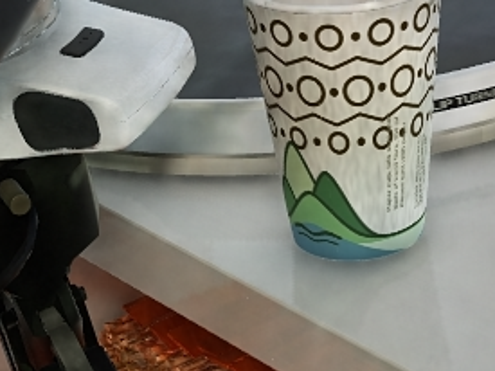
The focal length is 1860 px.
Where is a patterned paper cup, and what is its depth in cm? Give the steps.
Pixel: (377, 166)
Opposite edges: (270, 130), (431, 130)
Size in pixels = 431 - 270 = 161 px
True size ≈ 6.9 cm
Distance = focal length · true size / size in pixels = 1860 · 6.9 / 161 = 79.7 cm
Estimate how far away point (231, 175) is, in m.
0.897
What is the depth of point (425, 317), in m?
0.760
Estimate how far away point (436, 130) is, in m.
0.888
